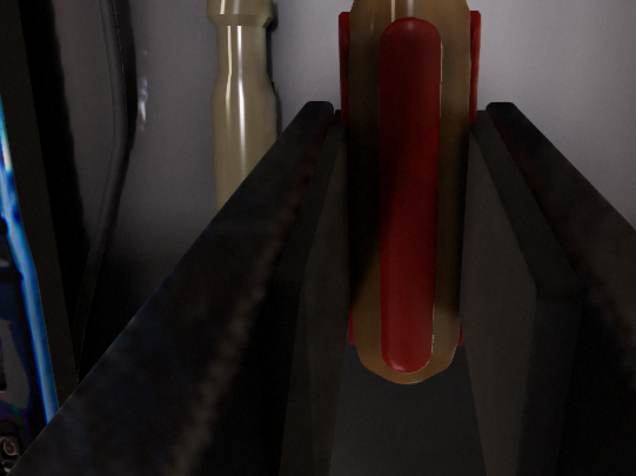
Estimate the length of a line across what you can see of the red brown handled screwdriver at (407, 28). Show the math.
Physical size ≈ 1.7 cm
Edges: (338, 28), (480, 28)
Apparent size = 480 - 338 = 142 px
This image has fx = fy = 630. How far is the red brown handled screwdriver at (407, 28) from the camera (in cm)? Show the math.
Distance from the camera = focal length · physical size / apparent size = 630 · 1.7 / 142 = 7.5 cm
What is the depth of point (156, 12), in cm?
13.9
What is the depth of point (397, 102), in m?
0.07
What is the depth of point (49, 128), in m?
0.15
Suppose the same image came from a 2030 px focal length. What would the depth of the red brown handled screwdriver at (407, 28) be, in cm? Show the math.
Distance from the camera = focal length · physical size / apparent size = 2030 · 1.7 / 142 = 24.3 cm
